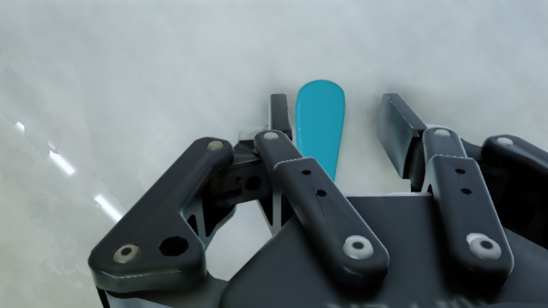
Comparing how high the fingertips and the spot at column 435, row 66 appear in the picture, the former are lower.
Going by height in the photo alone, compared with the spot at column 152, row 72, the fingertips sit lower.
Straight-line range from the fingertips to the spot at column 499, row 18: 8.7 cm.
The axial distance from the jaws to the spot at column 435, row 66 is 1.5 cm.
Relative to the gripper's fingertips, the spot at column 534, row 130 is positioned 10.4 cm right, 1.5 cm down and 0.5 cm forward.
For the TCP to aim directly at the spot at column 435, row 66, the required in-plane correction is 5.1 cm right and 1.5 cm up.
